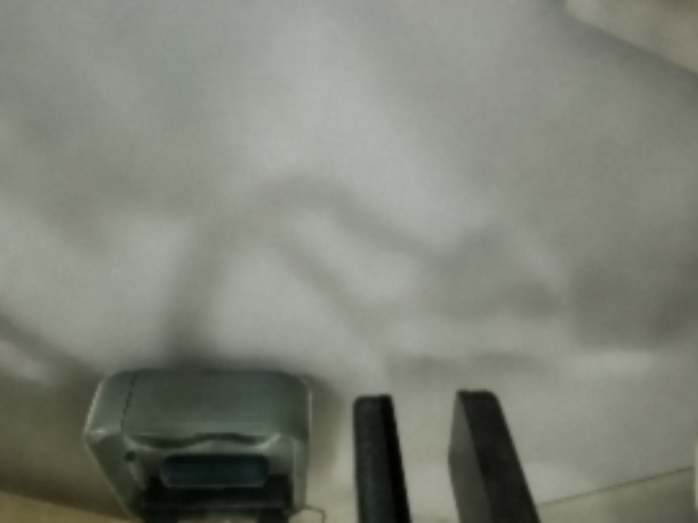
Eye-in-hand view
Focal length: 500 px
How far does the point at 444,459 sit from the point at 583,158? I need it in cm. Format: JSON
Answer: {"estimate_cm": 10.8}
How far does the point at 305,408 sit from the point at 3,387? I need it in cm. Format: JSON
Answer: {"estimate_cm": 6.2}
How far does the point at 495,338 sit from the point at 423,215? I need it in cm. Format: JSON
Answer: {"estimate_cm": 4.0}
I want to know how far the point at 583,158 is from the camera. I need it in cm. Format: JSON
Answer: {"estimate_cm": 6.7}
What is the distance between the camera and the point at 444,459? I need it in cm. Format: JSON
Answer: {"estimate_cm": 15.6}
